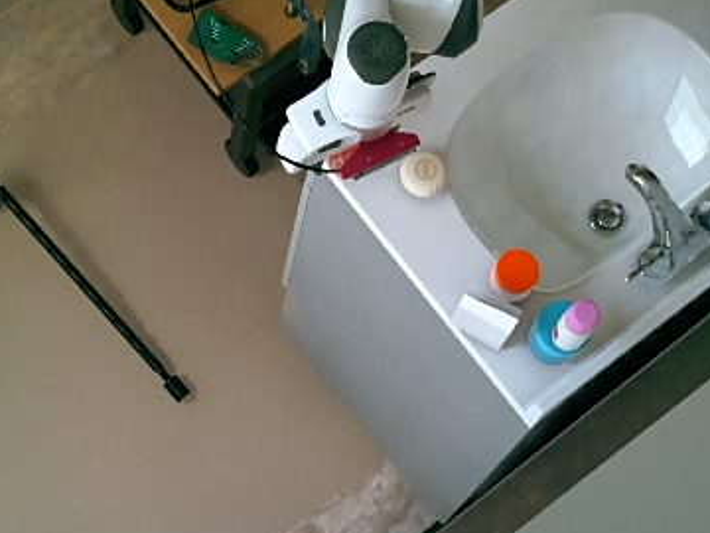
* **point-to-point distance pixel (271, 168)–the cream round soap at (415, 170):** 0.97 m.
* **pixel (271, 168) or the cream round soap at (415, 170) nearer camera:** The cream round soap at (415, 170).
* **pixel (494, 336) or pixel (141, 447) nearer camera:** Pixel (494, 336).
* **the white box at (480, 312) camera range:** 2.34 m.
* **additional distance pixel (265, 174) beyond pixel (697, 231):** 0.92 m.
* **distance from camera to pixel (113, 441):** 3.23 m.
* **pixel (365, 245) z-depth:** 2.57 m.
